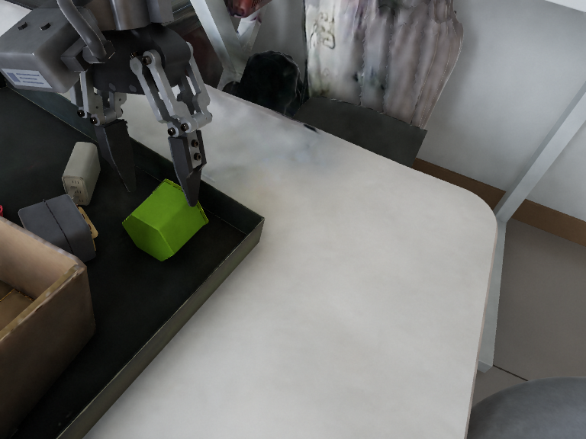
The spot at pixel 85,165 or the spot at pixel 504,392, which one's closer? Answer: The closer one is the spot at pixel 85,165.
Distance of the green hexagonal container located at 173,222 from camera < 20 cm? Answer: No.
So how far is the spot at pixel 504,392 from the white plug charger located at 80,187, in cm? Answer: Around 51.2 cm, point to point.
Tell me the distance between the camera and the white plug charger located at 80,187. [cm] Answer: 36.7 cm, roughly.
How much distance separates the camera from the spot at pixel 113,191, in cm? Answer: I'd say 40.1 cm.
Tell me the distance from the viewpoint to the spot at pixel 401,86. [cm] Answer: Around 75.4 cm.
